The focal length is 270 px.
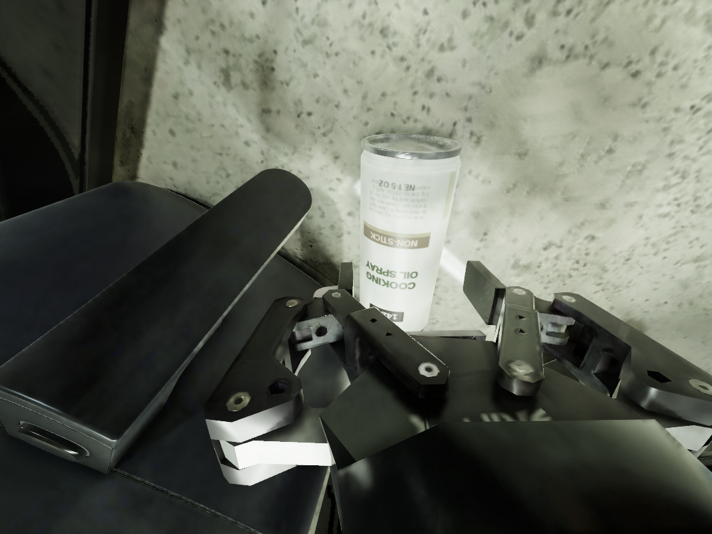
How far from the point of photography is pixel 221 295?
0.105 metres

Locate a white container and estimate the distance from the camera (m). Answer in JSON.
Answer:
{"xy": [412, 174], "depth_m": 0.122}

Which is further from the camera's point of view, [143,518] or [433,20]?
[433,20]

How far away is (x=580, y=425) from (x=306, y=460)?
0.062 m

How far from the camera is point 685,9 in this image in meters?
0.108

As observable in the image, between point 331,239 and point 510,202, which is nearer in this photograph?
point 510,202

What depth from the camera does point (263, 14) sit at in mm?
146

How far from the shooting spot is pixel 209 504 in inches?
4.40

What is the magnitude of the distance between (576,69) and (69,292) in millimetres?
261

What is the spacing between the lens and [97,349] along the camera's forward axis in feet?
0.263

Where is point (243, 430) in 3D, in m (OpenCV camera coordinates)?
(-0.027, 0.040, 0.067)

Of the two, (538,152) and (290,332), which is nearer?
(290,332)

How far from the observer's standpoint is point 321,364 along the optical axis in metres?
0.183

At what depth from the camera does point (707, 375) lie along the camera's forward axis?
0.236 ft

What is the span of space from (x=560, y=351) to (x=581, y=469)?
101 mm

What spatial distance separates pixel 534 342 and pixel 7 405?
5.78 inches

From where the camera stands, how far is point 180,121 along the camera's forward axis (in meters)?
0.190

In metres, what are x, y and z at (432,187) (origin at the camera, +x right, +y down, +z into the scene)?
(0.037, -0.038, 0.126)
